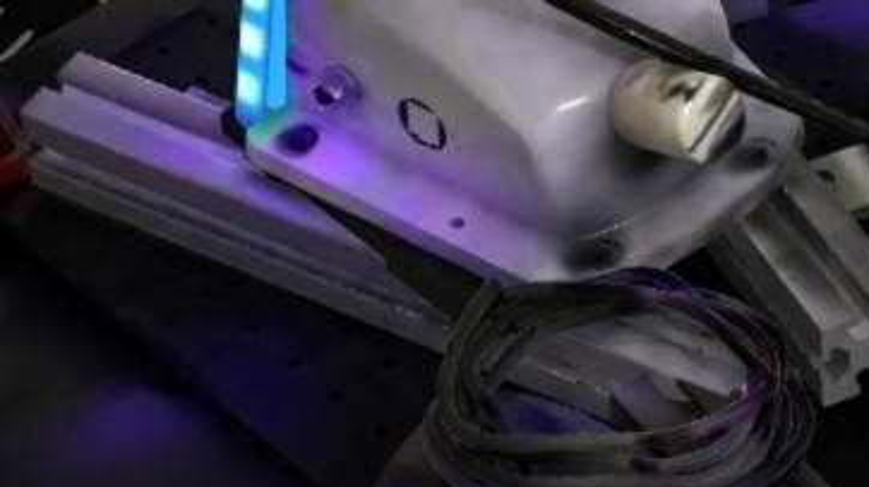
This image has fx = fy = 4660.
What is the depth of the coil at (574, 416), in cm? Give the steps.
Actual size ~ 13.5 cm
Edge pixels: (427, 456), (794, 358)
Size in the image = sqrt((794 - 427)**2 + (456 - 358)**2) = 380 px
Depth = focal length * actual size / size in the image = 4660 * 13.5 / 380 = 165.6 cm
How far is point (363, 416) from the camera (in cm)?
175.0
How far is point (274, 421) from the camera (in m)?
1.749
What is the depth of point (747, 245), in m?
1.753
